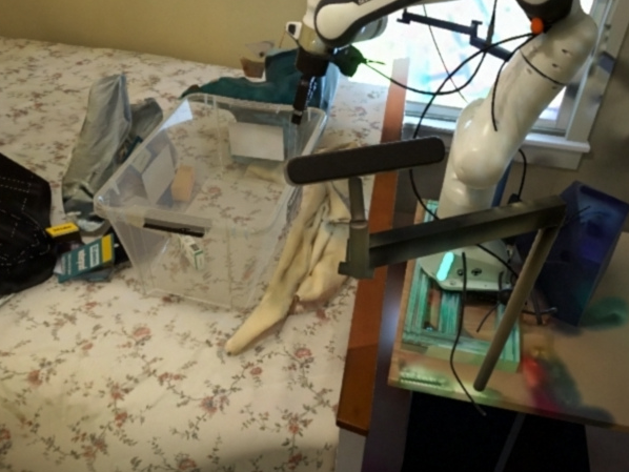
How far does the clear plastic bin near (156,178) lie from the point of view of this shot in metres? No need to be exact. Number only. 1.6
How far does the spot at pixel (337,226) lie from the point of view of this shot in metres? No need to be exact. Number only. 1.6
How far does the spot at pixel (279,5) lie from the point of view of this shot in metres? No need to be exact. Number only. 2.4
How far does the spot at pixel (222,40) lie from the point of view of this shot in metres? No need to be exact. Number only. 2.5
